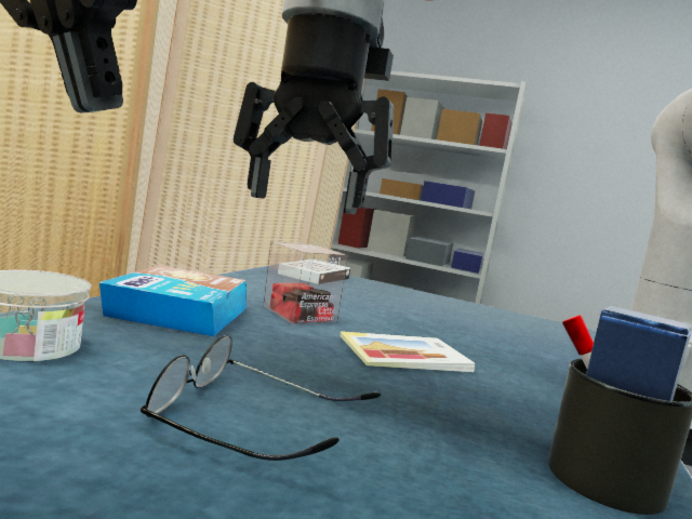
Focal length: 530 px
(1) The book at pixel 441,356 vs the clear plastic jar at pixel 26,330: is the first one nearer the camera? Return a boolean.
Solution: false
(2) the eyeglasses at pixel 213,369 or the surface at 42,457 nearer to camera
Solution: the surface at 42,457
(3) How far is the black round pen holder at pixel 625,474 from me, looking through this camera?
Solution: about 39.1 centimeters
